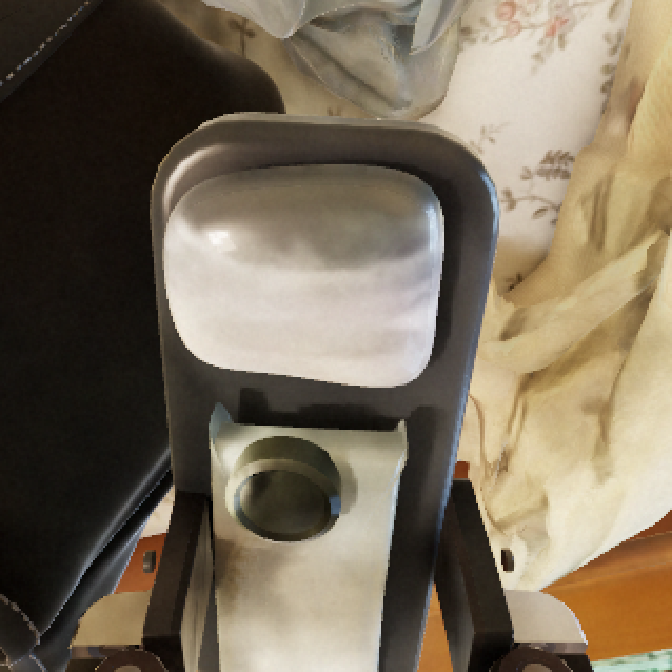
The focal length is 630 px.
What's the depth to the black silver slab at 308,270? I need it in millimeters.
Roughly 91 mm.

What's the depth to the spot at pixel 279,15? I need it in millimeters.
Roughly 254 mm.

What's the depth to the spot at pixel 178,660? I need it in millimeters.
Roughly 107 mm.

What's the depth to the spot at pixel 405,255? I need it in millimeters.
Roughly 90 mm.

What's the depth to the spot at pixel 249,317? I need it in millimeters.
Roughly 95 mm.

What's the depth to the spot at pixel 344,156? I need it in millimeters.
Roughly 94 mm.

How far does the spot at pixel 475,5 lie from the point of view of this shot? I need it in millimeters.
Roughly 332 mm.

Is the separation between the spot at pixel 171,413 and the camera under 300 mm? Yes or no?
Yes.

